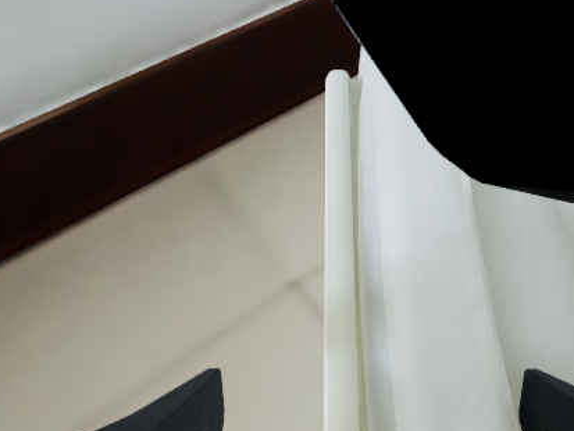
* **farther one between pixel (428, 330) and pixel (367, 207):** pixel (367, 207)
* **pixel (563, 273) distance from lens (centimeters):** 14.2
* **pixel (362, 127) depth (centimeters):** 17.4
